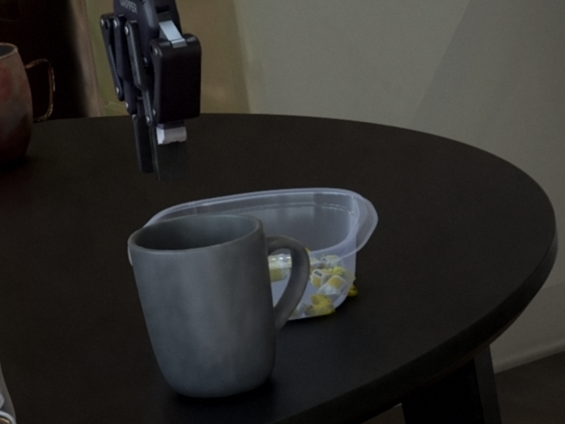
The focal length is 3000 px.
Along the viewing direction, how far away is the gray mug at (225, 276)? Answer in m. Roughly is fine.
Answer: Roughly 1.9 m
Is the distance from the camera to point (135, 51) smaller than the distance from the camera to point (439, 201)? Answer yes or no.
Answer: Yes
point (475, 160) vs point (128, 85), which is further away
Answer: Point (475, 160)
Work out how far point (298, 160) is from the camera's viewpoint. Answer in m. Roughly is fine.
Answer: Roughly 2.5 m
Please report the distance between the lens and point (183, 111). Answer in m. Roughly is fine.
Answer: Roughly 1.9 m
